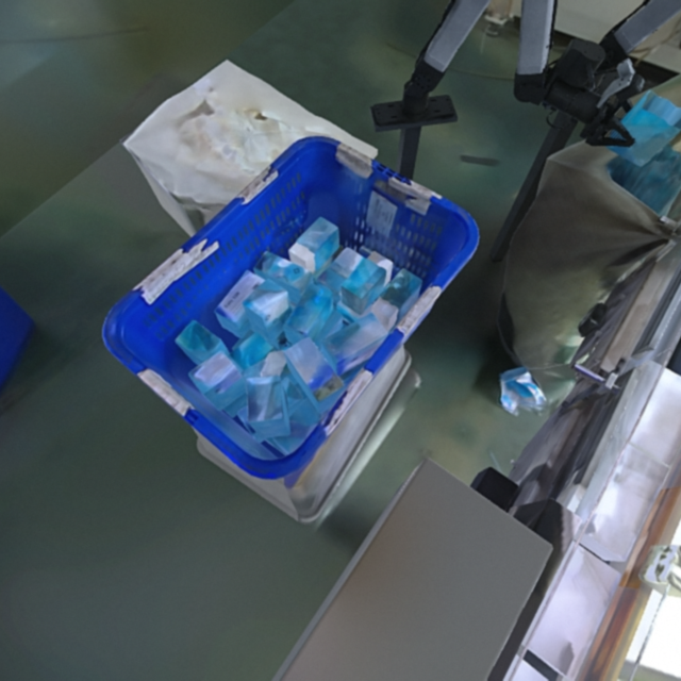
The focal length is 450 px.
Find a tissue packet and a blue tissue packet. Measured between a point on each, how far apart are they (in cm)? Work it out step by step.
Tissue packet: at (270, 397), depth ≈ 86.7 cm
Blue tissue packet: at (661, 125), depth ≈ 89.6 cm
Gap across the image ≈ 94.4 cm
Depth gap = 89.6 - 86.7 = 2.9 cm
Total distance = √(gap across the image² + depth gap²) = √(94.4² + 2.9²) = 94.4 cm
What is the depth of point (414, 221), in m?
1.073
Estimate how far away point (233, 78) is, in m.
1.737
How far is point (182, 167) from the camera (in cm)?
159.5
